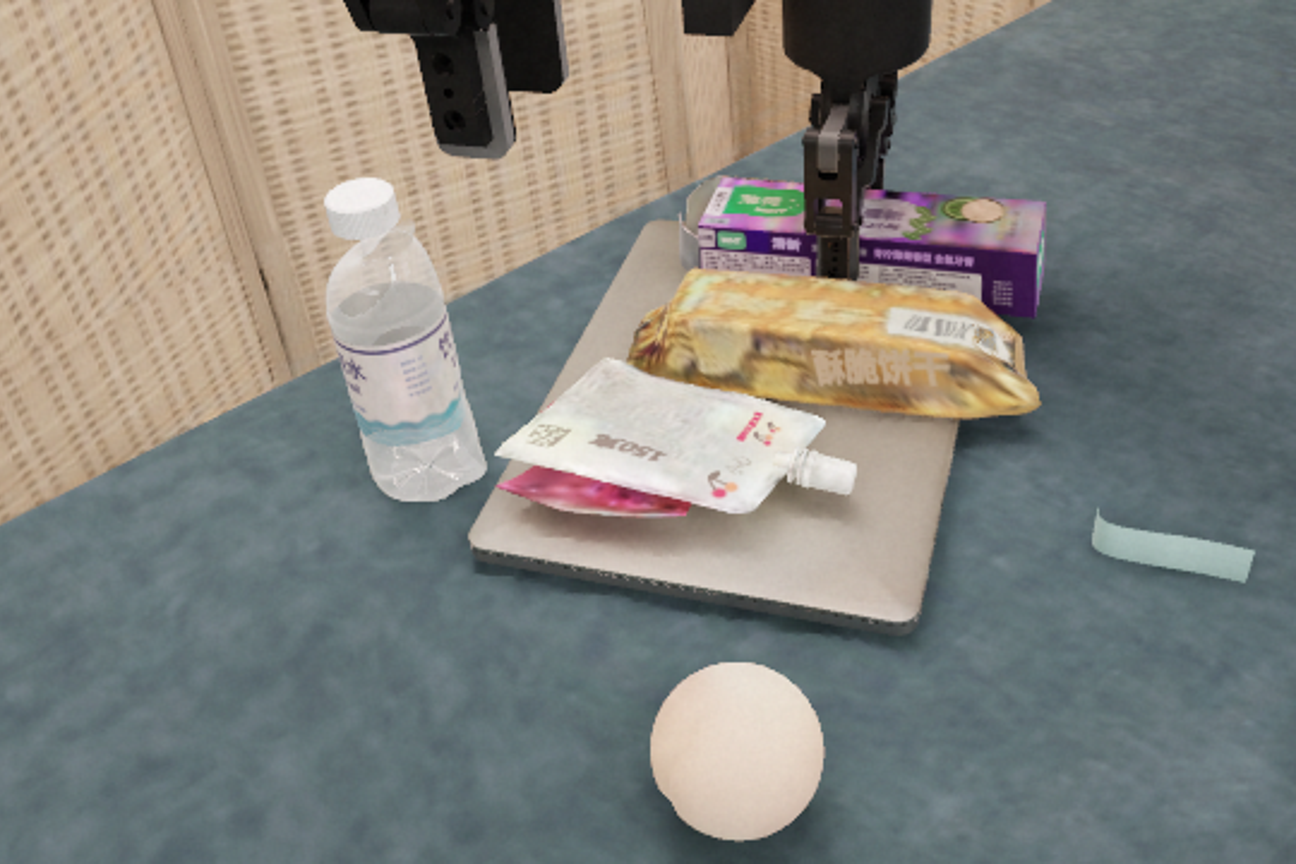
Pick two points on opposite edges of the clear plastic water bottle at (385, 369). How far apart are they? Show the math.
Physical size ≈ 5.3 cm
Endpoints: (346, 381), (455, 350)
Size in the image = sqrt((455 - 346)^2 + (381 - 350)^2) = 113 px
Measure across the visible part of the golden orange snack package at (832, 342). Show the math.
Physical size ≈ 20.0 cm
Endpoints: (640, 323), (1024, 361)
Size in the image = sqrt((1024 - 640)^2 + (361 - 323)^2) = 386 px
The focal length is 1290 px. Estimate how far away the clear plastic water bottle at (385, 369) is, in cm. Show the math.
Depth = focal length * physical size / size in the image = 1290 * 5.3 / 113 = 60.5 cm
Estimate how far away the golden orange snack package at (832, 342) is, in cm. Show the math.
Depth = focal length * physical size / size in the image = 1290 * 20.0 / 386 = 66.8 cm
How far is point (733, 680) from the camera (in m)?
0.462
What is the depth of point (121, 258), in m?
1.178
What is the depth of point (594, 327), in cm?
72.7
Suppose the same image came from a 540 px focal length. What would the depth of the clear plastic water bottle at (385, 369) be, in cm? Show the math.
Depth = focal length * physical size / size in the image = 540 * 5.3 / 113 = 25.3 cm
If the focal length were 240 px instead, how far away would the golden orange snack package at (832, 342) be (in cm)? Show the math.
Depth = focal length * physical size / size in the image = 240 * 20.0 / 386 = 12.4 cm
